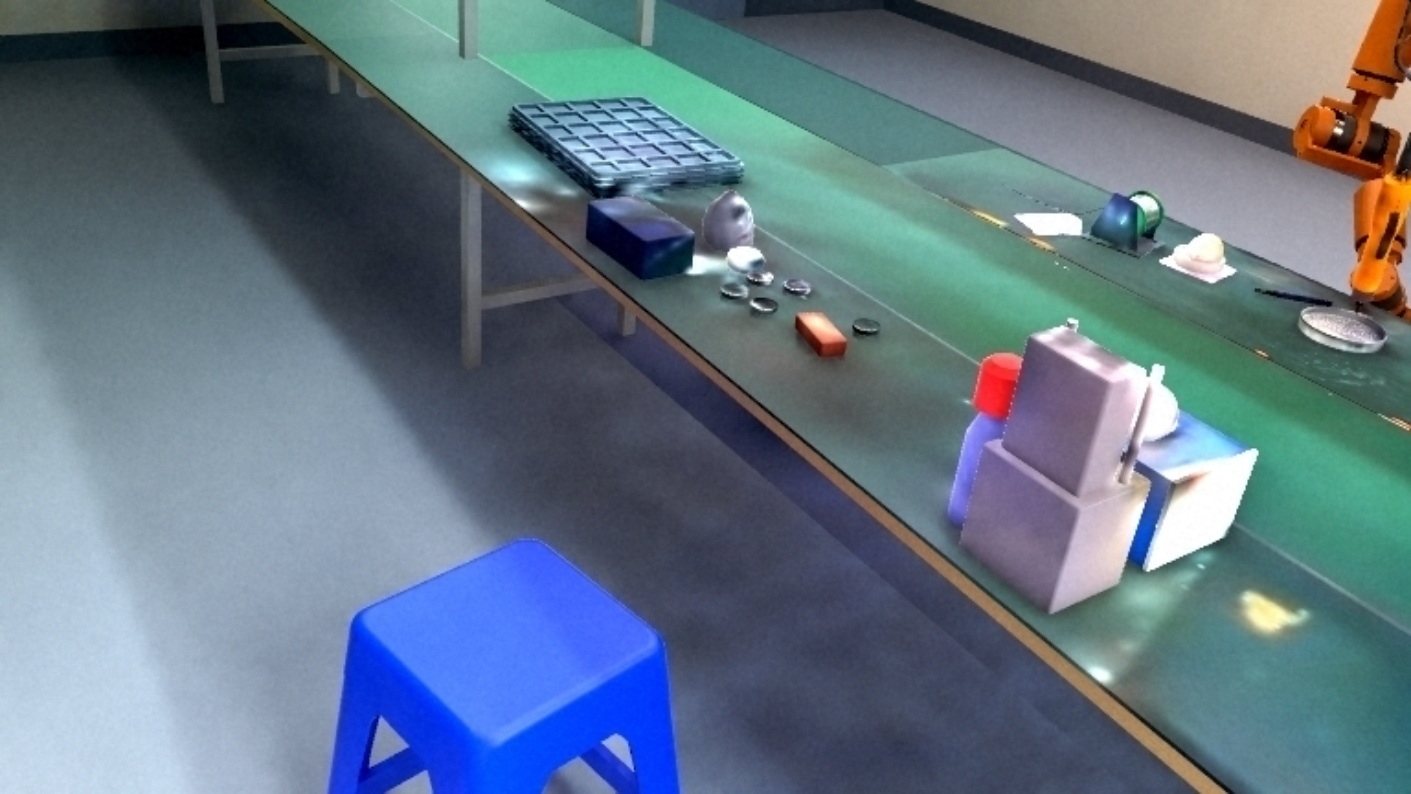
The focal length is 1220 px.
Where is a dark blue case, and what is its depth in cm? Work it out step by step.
Pixel: (632, 239)
Endpoints: (588, 204), (690, 270)
Size in pixels = √((690 − 588)² + (270 − 204)²) = 121 px
Real size ≈ 18.1 cm
Depth = focal length × real size / size in pixels = 1220 × 18.1 / 121 = 182.5 cm
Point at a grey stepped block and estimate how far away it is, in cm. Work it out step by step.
Pixel: (1062, 451)
Endpoints: (1023, 595), (1105, 348)
Size in pixels = √((1105 − 1023)² + (595 − 348)²) = 260 px
Real size ≈ 24.5 cm
Depth = focal length × real size / size in pixels = 1220 × 24.5 / 260 = 115.0 cm
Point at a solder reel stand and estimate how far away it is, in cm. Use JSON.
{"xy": [1130, 236], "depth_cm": 193.3}
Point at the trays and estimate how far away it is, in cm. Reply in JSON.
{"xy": [564, 135], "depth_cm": 209.2}
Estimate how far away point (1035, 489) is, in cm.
110.1
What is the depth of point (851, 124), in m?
2.409
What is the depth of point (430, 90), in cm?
234.5
